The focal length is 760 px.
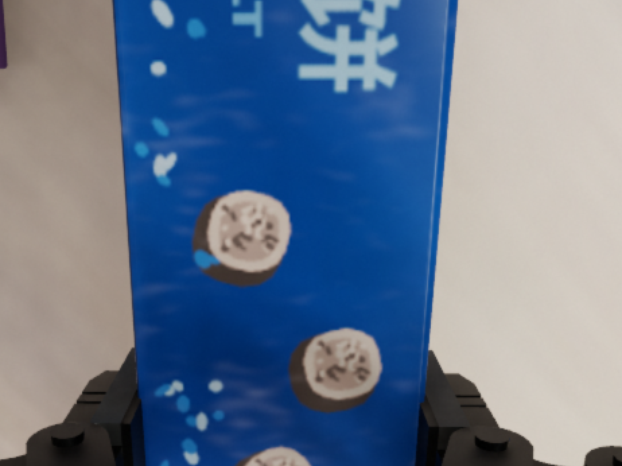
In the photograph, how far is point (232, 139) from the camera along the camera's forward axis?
4.55 inches

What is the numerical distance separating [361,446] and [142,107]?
66mm

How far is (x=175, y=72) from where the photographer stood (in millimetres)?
113

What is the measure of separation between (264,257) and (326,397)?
0.026 metres

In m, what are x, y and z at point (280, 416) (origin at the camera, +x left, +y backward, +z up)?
(0.005, -0.125, -0.031)

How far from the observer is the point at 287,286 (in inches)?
4.75

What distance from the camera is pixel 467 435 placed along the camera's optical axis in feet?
0.369

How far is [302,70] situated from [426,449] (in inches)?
2.40

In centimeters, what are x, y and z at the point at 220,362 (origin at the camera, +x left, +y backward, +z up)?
(1.5, -12.3, -2.2)

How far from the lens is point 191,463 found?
0.417 ft

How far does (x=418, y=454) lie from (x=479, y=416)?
0.013m

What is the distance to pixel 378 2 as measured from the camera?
0.367 ft

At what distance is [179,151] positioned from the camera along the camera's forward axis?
0.116 metres

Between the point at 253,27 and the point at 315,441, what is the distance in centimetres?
6.6

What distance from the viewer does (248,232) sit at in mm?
119

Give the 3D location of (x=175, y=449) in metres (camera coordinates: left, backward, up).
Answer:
(0.023, -0.127, -0.037)

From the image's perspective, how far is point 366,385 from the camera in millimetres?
124
